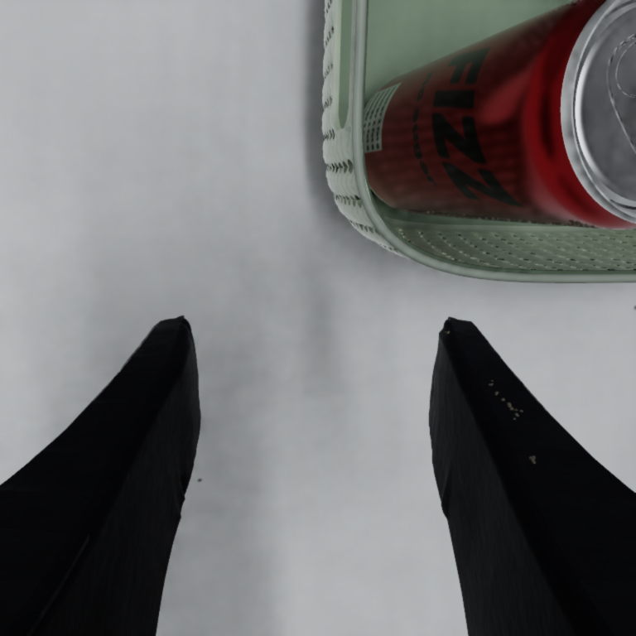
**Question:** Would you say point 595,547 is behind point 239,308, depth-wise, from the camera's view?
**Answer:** no

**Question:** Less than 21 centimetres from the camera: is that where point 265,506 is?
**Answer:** no

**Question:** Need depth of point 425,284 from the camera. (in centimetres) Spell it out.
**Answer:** thirty-one centimetres

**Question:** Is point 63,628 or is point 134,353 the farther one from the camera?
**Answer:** point 134,353

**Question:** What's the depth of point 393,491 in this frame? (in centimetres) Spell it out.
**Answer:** thirty-two centimetres

